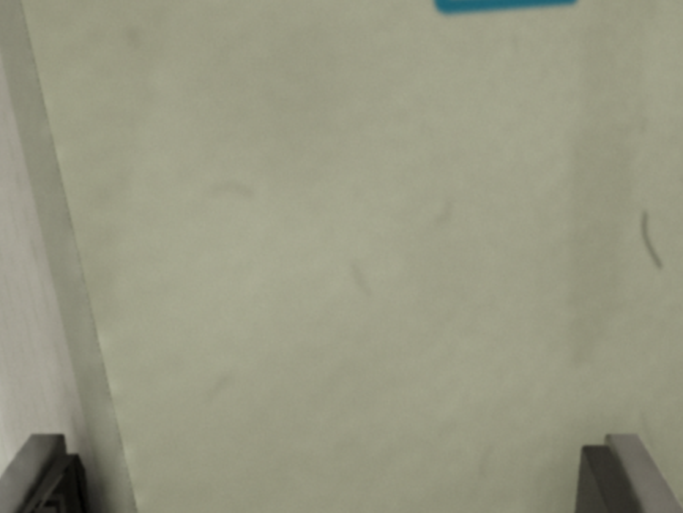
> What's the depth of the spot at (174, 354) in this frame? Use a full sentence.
The camera sees the spot at (174, 354) at a depth of 0.096 m.
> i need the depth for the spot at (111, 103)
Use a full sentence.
Judging by eye, the spot at (111, 103) is 0.095 m from the camera.
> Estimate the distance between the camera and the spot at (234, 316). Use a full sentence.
Relative to the camera, the spot at (234, 316) sits at a depth of 0.100 m.
